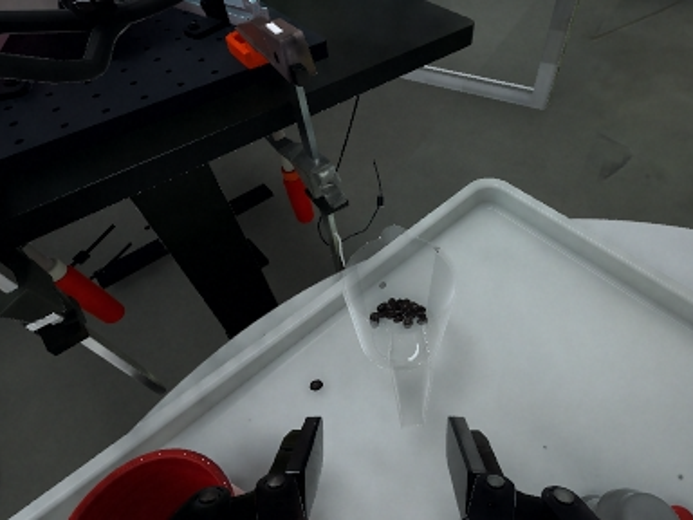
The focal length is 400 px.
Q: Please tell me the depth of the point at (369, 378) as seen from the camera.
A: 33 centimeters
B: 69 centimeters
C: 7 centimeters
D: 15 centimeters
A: A: 33 centimeters
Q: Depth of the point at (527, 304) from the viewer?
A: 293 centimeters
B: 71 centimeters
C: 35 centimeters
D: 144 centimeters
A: C: 35 centimeters
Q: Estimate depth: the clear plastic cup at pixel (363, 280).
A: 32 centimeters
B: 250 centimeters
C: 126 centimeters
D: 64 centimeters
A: A: 32 centimeters
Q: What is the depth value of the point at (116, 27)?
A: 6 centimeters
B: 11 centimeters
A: B: 11 centimeters
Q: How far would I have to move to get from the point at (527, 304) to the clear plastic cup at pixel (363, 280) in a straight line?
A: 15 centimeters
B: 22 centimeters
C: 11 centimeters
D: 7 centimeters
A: A: 15 centimeters
